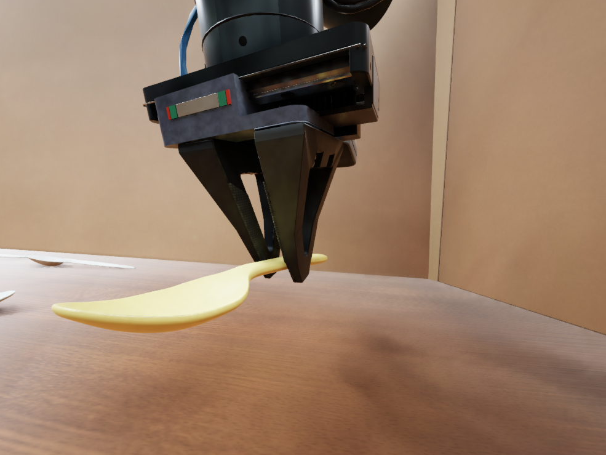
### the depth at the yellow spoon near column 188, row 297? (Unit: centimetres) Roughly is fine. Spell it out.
Eight centimetres

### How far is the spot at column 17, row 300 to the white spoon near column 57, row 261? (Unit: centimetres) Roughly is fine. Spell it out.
Twenty-three centimetres

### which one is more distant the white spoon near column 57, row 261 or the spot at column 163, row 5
The spot at column 163, row 5

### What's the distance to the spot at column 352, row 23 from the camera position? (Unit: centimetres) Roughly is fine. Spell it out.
Seven centimetres

